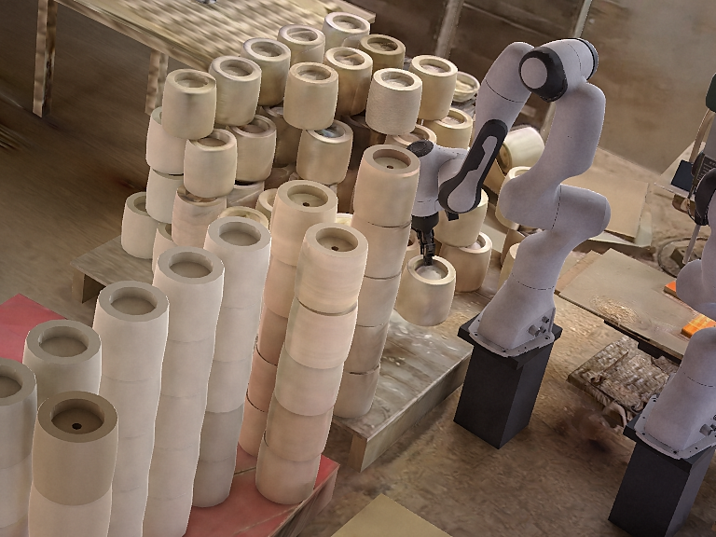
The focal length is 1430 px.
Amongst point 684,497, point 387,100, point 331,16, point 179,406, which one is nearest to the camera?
point 179,406

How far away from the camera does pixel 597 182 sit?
15.446 ft

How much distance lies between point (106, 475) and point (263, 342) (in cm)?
84.4

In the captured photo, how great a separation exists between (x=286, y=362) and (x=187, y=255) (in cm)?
36.4

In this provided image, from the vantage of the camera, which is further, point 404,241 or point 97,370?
point 404,241

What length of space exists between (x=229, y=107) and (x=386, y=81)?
1.415ft

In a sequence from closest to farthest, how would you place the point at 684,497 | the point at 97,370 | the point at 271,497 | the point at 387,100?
the point at 97,370
the point at 271,497
the point at 684,497
the point at 387,100

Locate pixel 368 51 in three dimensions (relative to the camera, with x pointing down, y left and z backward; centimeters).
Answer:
(-57.7, -2.9, -380.6)

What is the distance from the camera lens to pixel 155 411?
2.613 m

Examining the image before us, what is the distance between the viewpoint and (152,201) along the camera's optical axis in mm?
3665

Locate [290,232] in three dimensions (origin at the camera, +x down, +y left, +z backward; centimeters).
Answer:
(-7.2, 13.5, -286.6)

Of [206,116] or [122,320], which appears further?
[206,116]

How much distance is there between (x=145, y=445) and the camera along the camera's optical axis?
2.638m

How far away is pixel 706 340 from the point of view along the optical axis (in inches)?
122.08

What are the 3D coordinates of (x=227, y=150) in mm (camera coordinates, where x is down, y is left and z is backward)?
(-289, 321, -3507)

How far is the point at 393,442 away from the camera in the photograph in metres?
3.500

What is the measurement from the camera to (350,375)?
3.301m

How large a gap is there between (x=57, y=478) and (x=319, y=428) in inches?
33.77

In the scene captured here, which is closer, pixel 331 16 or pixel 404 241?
pixel 404 241

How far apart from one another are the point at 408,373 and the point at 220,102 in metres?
0.825

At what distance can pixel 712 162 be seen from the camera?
338.1cm

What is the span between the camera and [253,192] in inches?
143.23

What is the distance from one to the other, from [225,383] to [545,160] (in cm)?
89.5
